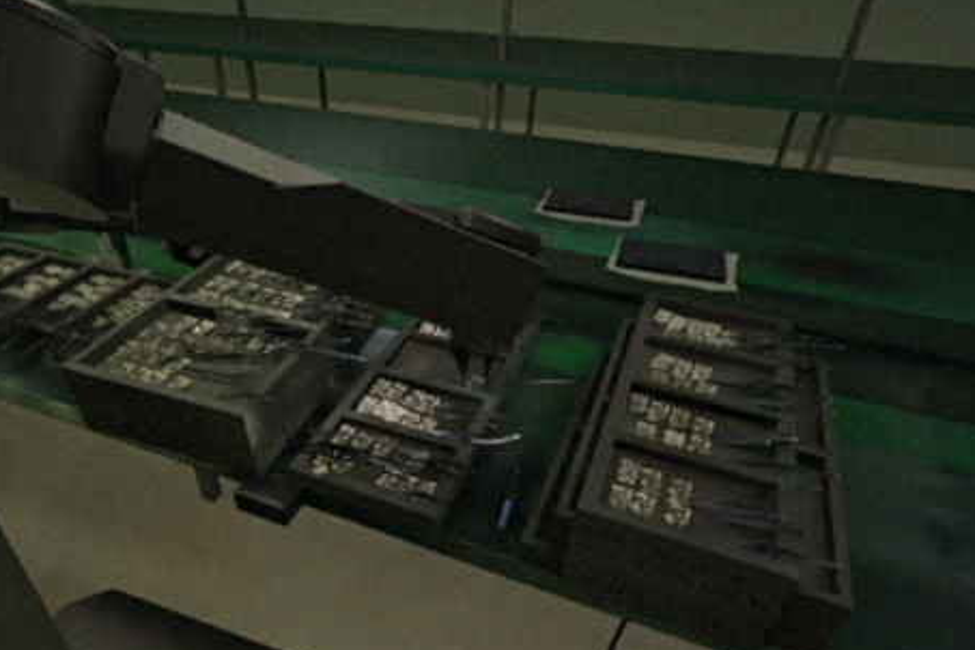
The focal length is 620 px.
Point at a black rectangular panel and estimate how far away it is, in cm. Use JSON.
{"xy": [670, 267], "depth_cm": 135.6}
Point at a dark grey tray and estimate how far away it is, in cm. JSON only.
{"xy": [412, 351], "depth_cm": 107.2}
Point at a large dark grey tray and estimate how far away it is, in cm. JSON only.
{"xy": [212, 431], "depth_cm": 83.6}
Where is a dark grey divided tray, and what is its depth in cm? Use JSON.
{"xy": [76, 265], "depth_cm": 123.7}
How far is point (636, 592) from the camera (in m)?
0.688
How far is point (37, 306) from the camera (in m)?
1.118
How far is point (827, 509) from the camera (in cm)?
71.4
